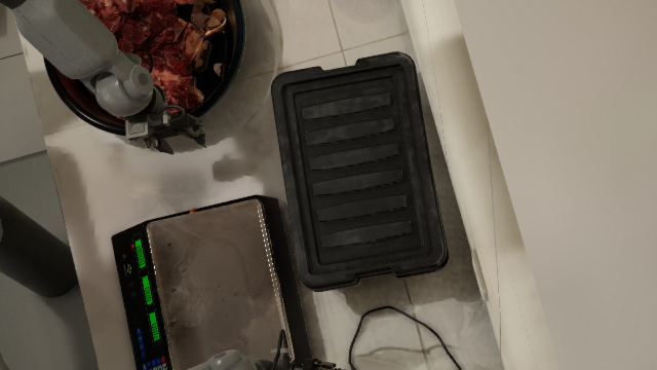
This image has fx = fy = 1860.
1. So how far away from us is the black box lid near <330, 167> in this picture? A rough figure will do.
Approximately 344 centimetres
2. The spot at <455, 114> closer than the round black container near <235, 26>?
Yes
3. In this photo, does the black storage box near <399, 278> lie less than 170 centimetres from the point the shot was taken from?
No
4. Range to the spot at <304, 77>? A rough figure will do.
Approximately 348 centimetres
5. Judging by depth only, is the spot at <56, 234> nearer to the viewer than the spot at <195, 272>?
No
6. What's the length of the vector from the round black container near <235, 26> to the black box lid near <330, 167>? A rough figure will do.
Approximately 35 centimetres
